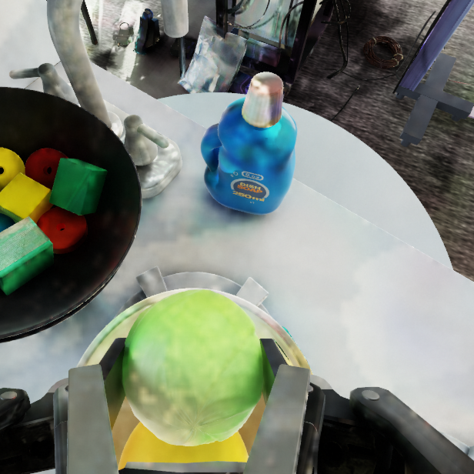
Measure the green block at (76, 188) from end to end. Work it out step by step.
Real span ≈ 3.9 cm
Opposite edges: (70, 211), (84, 161)
Span in pixels = √((84 − 70)² + (211 − 161)²) = 52 px
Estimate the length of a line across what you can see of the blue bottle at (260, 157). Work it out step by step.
Real span ≈ 7.0 cm
Opposite edges: (200, 143), (294, 166)
Span in pixels = √((294 − 200)² + (166 − 143)²) = 97 px
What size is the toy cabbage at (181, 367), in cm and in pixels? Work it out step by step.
Real span ≈ 5.6 cm
Opposite edges: (122, 367), (263, 367)
Span in pixels = 263 − 122 = 141 px
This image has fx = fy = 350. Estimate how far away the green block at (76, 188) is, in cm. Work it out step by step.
Distance from the camera = focal length × real span ÷ span in pixels = 350 × 3.9 ÷ 52 = 26.2 cm
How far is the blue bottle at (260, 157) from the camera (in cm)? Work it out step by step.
Distance from the camera = focal length × real span ÷ span in pixels = 350 × 7.0 ÷ 97 = 25.3 cm
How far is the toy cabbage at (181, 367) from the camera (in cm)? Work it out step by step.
Distance from the camera = focal length × real span ÷ span in pixels = 350 × 5.6 ÷ 141 = 13.9 cm
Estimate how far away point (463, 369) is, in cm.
25.0
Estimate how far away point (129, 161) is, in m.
0.249
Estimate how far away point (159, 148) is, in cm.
32.0
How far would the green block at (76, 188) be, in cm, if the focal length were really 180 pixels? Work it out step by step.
Distance from the camera = focal length × real span ÷ span in pixels = 180 × 3.9 ÷ 52 = 13.5 cm
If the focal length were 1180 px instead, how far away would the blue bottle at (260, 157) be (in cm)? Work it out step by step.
Distance from the camera = focal length × real span ÷ span in pixels = 1180 × 7.0 ÷ 97 = 85.2 cm
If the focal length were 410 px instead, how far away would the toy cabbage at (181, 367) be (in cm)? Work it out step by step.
Distance from the camera = focal length × real span ÷ span in pixels = 410 × 5.6 ÷ 141 = 16.3 cm
